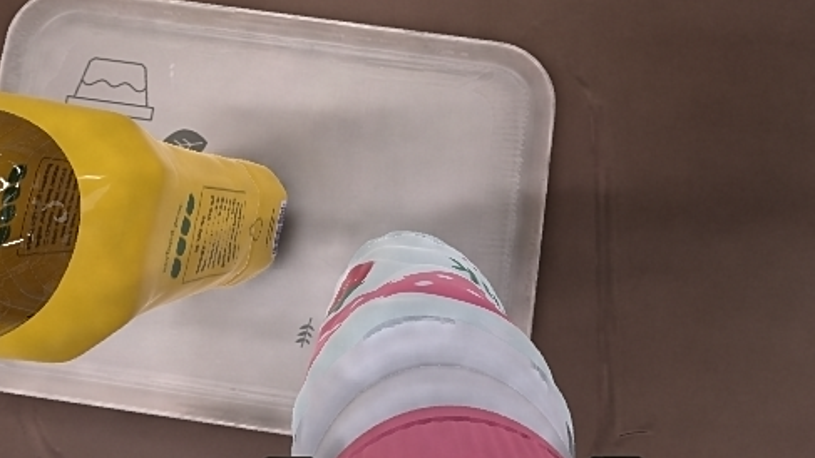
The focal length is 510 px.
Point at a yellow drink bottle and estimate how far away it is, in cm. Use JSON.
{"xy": [29, 226], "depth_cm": 10.0}
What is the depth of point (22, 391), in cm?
26.4
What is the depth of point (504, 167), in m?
0.284
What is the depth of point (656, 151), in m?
0.287
